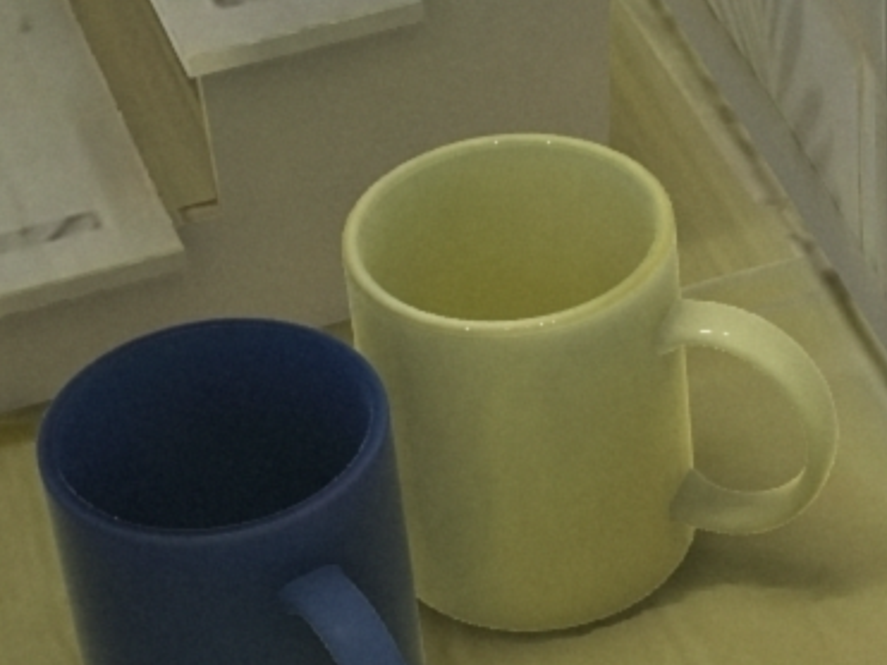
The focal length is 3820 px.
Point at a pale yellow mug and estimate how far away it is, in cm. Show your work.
Pixel: (498, 391)
Edges: (535, 134), (648, 593)
Size in the image = √((648 − 535)² + (593 − 134)²) = 473 px
True size ≈ 11.7 cm
Distance = focal length × true size ÷ size in the image = 3820 × 11.7 ÷ 473 = 94.5 cm
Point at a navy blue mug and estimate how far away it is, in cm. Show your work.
Pixel: (228, 534)
Edges: (69, 608), (411, 560)
Size in the image = √((411 − 69)² + (608 − 560)²) = 345 px
True size ≈ 7.8 cm
Distance = focal length × true size ÷ size in the image = 3820 × 7.8 ÷ 345 = 86.4 cm
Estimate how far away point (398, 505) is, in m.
0.873
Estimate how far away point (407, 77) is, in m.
1.008
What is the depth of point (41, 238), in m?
0.998
